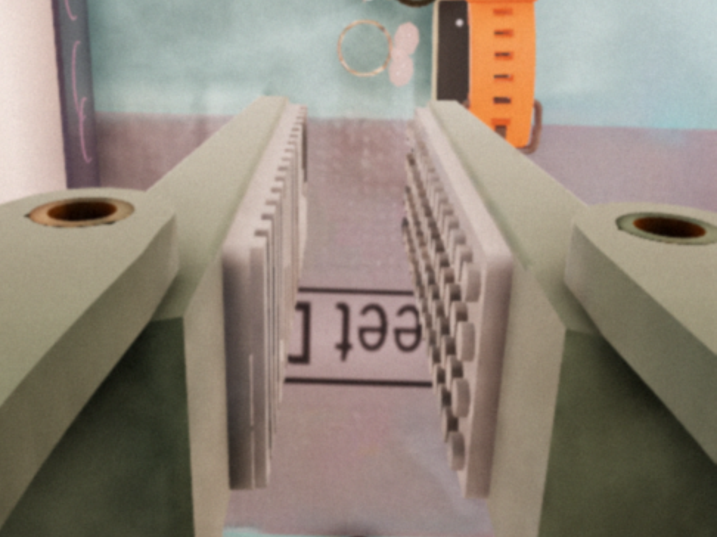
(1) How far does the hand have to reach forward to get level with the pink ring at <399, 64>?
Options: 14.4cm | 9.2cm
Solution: 14.4cm
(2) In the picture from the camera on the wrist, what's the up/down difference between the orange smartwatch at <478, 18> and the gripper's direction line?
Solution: 1.9cm up.
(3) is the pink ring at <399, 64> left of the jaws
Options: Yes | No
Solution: No
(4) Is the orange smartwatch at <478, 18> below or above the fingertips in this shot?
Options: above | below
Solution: above
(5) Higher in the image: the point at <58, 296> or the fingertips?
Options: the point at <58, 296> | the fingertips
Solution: the fingertips
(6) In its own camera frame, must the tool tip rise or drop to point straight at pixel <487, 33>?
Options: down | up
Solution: up
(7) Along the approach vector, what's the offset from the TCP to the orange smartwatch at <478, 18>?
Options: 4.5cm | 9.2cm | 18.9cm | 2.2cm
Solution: 9.2cm
